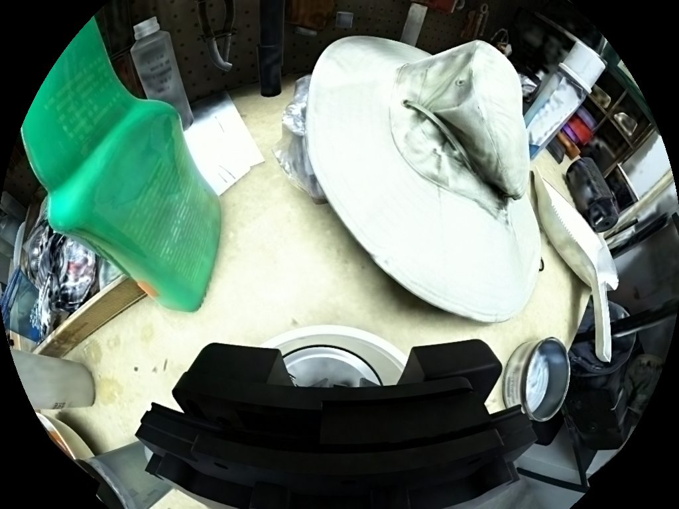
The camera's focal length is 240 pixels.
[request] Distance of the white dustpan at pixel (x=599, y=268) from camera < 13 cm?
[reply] no
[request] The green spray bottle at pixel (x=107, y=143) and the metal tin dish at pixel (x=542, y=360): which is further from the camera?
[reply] metal tin dish
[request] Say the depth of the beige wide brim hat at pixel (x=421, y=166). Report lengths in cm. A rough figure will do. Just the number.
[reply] 18
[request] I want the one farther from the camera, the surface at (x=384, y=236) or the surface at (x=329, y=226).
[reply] surface at (x=329, y=226)
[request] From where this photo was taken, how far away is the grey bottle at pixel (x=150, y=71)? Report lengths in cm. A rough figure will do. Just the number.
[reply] 15
